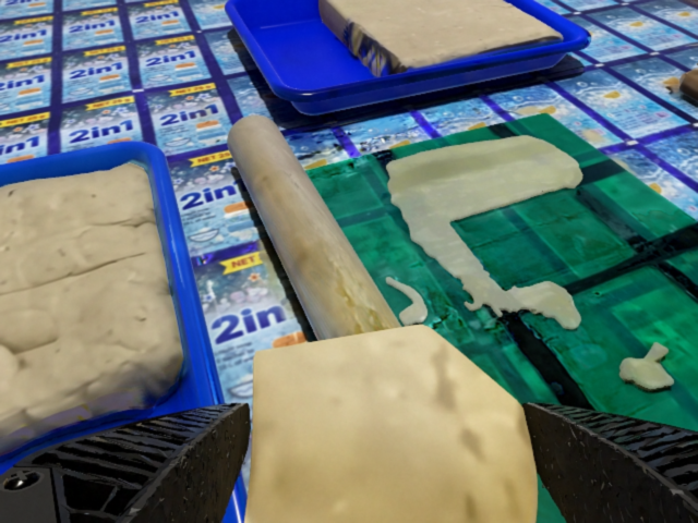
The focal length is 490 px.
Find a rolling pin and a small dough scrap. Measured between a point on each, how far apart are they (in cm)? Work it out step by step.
Rolling pin: pixel (345, 299), depth ≈ 25.1 cm
Small dough scrap: pixel (648, 369), depth ≈ 26.4 cm
Gap in the image plane ≈ 17.0 cm
Depth gap = 26.4 - 25.1 = 1.3 cm
Distance = √(gap in the image plane² + depth gap²) = √(17.0² + 1.3²) = 17.0 cm
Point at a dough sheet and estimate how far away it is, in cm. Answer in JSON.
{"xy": [414, 184], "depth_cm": 37.7}
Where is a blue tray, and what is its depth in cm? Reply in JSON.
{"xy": [299, 35], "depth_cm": 57.1}
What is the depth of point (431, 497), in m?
0.114
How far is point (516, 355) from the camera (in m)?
0.277
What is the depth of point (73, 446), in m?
0.087
